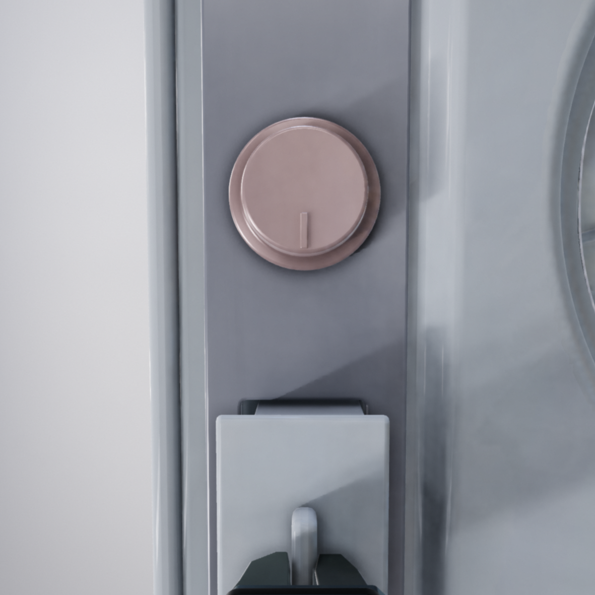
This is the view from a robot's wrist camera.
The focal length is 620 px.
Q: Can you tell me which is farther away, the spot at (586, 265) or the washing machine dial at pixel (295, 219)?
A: The spot at (586, 265).
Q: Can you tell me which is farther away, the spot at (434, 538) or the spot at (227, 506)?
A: The spot at (434, 538).
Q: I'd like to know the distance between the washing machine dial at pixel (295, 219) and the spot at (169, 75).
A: About 6.7 cm.
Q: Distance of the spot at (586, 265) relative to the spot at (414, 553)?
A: About 16.2 cm.
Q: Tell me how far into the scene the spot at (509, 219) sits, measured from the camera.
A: About 19.1 cm.
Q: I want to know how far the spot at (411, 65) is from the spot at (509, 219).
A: About 6.2 cm.
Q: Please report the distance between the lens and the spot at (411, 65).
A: About 20.6 cm.
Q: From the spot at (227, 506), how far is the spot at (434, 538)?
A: About 7.5 cm.
